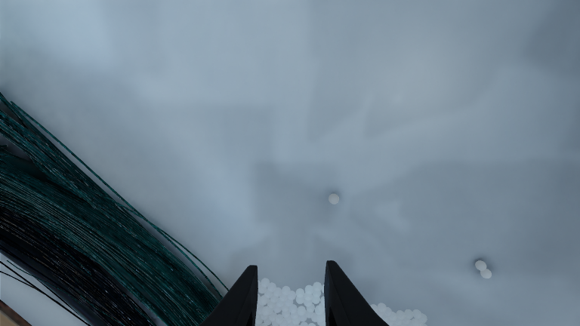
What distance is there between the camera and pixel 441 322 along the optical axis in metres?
0.196

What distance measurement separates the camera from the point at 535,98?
13.7 cm

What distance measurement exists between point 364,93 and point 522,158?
0.293 ft

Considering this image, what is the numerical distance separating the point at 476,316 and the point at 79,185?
0.840 ft

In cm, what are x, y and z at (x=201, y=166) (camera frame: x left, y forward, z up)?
(4.8, 15.7, -0.2)

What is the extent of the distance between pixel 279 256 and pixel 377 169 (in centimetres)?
7.9

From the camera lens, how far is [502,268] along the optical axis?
17.7 centimetres

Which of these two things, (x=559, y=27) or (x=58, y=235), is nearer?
(x=559, y=27)

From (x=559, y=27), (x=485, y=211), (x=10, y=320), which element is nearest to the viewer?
(x=559, y=27)

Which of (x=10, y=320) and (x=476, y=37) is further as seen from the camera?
(x=10, y=320)

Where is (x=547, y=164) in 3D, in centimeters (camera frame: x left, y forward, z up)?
(-13.2, 15.0, -0.1)

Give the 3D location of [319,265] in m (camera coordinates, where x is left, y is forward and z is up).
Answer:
(-0.018, 0.180, -0.063)

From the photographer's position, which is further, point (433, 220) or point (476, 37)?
point (433, 220)

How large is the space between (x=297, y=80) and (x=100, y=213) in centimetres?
12.9

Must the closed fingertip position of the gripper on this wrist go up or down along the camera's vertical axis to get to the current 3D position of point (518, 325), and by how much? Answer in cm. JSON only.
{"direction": "down", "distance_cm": 6.7}

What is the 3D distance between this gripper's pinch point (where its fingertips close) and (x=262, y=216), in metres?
0.064

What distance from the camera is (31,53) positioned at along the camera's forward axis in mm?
137

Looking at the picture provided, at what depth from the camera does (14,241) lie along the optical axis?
0.171 m

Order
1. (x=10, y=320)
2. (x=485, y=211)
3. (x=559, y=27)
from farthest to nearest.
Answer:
(x=10, y=320) > (x=485, y=211) > (x=559, y=27)

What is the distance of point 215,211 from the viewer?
168 millimetres

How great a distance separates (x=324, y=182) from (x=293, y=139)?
0.096 ft

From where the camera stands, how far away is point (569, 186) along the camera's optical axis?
154 mm

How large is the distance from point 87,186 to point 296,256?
0.408 feet

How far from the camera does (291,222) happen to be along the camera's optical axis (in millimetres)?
169

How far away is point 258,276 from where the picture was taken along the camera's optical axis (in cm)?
18.6

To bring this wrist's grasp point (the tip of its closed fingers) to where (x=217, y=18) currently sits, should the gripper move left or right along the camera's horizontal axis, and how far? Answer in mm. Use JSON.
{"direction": "left", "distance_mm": 32}

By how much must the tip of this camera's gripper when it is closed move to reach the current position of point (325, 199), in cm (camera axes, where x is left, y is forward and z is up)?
(-1.9, 5.5, 2.1)
